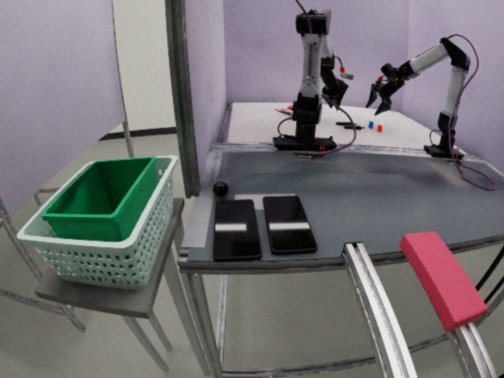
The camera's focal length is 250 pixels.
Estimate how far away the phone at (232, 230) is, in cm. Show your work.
Physical size ≈ 7.5 cm
Edges: (213, 231), (258, 229)
Size in the image = √((258 − 213)² + (231 − 229)²) = 45 px
Depth = focal length × physical size / size in the image = 250 × 7.5 / 45 = 41.7 cm
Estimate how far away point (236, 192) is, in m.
0.540
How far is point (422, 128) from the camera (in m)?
1.062
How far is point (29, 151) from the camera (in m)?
0.701
